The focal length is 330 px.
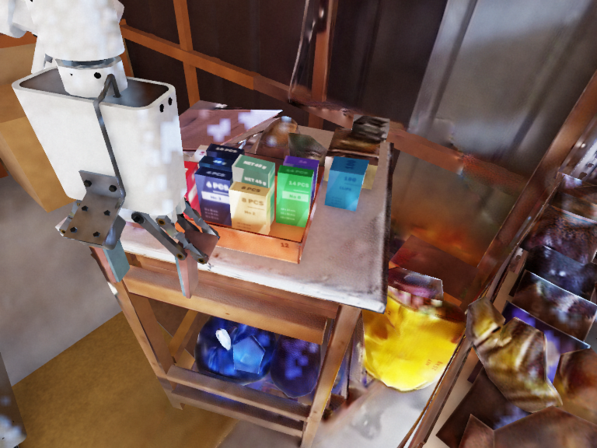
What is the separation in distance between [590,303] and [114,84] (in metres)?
0.675

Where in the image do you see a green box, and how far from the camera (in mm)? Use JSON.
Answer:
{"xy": [267, 171], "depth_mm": 456}

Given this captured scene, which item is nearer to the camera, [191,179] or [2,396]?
[191,179]

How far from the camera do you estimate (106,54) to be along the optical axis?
182 mm

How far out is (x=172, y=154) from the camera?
0.740 feet

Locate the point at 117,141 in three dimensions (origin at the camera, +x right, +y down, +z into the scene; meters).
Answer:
(-0.110, -0.050, 0.202)

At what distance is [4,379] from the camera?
2.687 ft

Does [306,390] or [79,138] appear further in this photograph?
[306,390]

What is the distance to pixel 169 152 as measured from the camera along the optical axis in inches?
8.68

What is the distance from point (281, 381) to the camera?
2.886 ft

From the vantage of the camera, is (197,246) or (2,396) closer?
(197,246)

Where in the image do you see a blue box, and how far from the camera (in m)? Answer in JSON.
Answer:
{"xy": [348, 178], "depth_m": 0.545}

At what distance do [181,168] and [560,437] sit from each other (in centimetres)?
43.2

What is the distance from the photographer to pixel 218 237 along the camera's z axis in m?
0.294

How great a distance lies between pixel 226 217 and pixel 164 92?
31.8 cm

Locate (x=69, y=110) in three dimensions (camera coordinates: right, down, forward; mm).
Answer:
(-133, -66, 193)

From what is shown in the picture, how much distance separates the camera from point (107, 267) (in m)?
0.314

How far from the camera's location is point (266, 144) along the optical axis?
0.638 m

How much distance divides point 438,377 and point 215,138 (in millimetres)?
982
